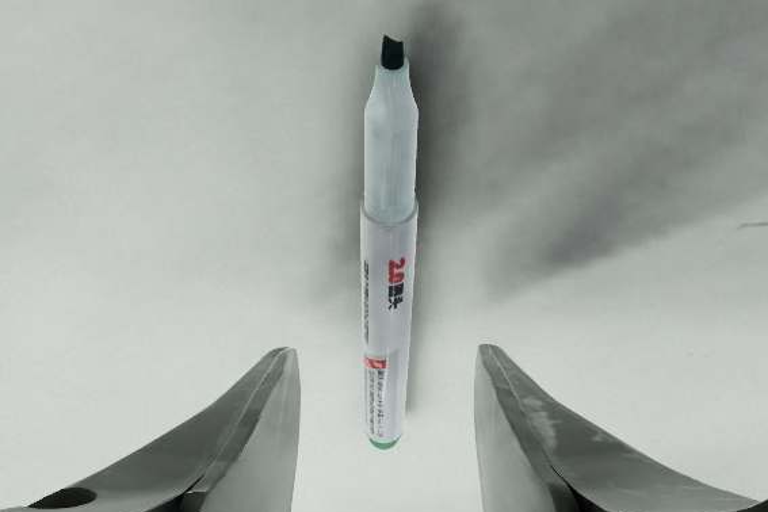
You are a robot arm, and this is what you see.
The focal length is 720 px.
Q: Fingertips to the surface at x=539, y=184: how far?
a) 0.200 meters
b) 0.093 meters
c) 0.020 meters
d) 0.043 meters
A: d
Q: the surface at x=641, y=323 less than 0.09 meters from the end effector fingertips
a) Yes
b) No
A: a
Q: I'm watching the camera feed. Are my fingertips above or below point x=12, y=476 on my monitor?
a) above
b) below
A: a
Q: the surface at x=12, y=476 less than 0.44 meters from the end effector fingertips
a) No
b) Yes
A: b
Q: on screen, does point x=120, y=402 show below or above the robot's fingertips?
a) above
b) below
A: b
